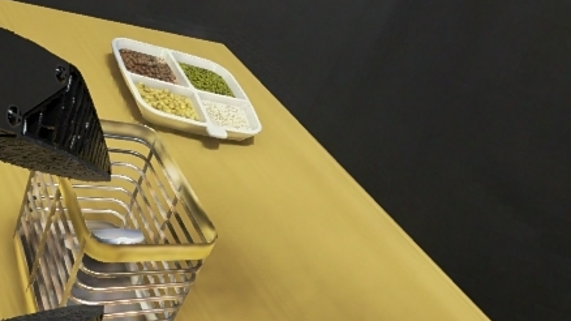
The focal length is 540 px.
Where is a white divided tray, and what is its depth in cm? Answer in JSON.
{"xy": [177, 103], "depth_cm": 58.7}
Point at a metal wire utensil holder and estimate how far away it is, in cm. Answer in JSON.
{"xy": [68, 285], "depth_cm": 26.2}
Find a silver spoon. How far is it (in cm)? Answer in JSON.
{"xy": [117, 232], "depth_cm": 20.2}
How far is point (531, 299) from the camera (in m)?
1.118
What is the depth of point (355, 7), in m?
1.135
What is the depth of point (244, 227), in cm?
49.3
